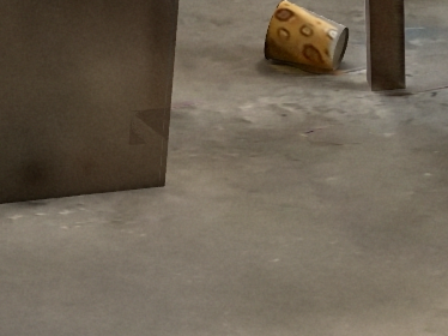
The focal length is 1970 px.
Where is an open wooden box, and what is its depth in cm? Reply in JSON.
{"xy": [52, 85], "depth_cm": 209.2}
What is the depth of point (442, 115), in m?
2.34
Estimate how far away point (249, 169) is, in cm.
220.5
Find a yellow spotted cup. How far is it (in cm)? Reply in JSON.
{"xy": [326, 48], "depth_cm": 245.5}
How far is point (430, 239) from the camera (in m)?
2.04
